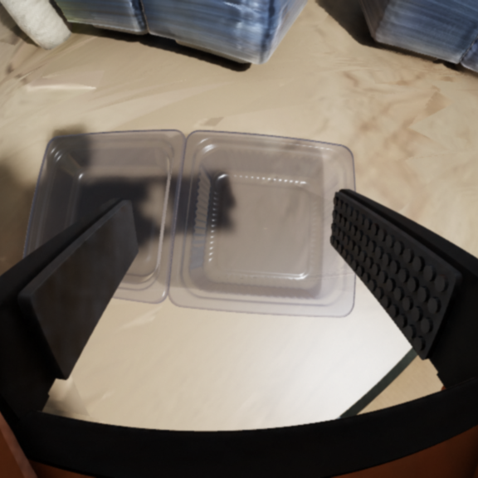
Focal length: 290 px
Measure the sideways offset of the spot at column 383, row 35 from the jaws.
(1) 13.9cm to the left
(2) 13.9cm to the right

2

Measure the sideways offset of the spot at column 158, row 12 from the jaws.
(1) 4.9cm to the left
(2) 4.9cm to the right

1

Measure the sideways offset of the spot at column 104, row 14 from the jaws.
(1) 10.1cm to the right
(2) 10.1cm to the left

2

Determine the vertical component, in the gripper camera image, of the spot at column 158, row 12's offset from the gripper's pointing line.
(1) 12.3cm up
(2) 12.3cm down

1

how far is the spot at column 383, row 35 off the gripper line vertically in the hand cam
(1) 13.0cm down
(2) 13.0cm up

2

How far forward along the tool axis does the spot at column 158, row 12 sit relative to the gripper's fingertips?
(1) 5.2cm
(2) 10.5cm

2

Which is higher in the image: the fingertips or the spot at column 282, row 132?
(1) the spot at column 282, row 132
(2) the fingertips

1

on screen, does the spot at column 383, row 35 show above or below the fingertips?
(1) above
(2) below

1

